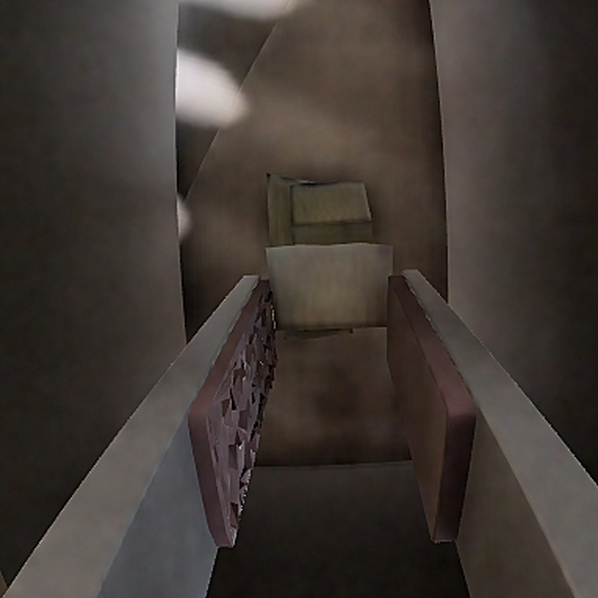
Question: point x=27, y=357 further than 3 cm from cam
Answer: Yep

Question: point x=467, y=28 further than 7 cm from cam
Answer: Yep

Question: point x=46, y=423 further than 3.5 cm from cam
Answer: Yep

Question: point x=493, y=172 further than 5 cm from cam
Answer: Yep

Question: point x=232, y=35 further than 24 cm from cam
Answer: Nope

Question: point x=526, y=562 further than 4 cm from cam
Answer: Nope

Question: How far away does point x=27, y=177 sit from the point where this was shot? Use cm.
Answer: Approx. 6.9 cm

Question: What's the 3D distance point x=232, y=35 to point x=493, y=172? Use cm.
Answer: Approx. 11.3 cm

